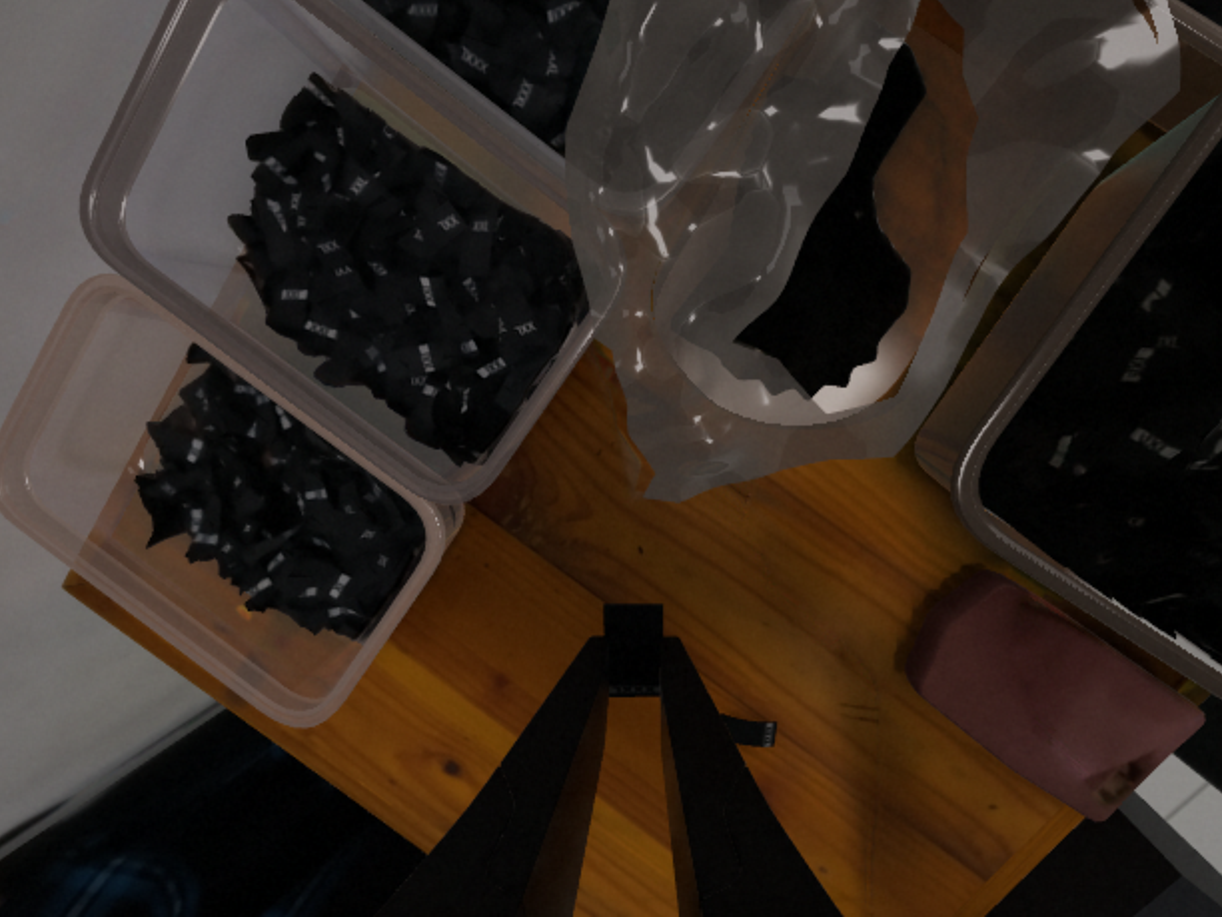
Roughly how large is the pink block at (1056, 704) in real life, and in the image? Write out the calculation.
True size: about 11.0 cm
Opposite edges: (926, 613), (1151, 771)
Size in the image = sqrt((1151 - 926)^2 + (771 - 613)^2) = 275 px
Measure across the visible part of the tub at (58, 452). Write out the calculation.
True size: about 18.0 cm
Opposite edges: (23, 381), (393, 629)
Size in the image = sqrt((393 - 23)^2 + (629 - 381)^2) = 445 px
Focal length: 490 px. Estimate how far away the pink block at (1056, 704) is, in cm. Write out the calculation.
Distance = focal length * true size / size in the image = 490 * 11.0 / 275 = 19.6 cm
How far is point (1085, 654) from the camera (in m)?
0.199
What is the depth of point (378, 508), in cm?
22.1
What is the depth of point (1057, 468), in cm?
16.3
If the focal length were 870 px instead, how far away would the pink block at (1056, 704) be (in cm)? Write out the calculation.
Distance = focal length * true size / size in the image = 870 * 11.0 / 275 = 34.8 cm
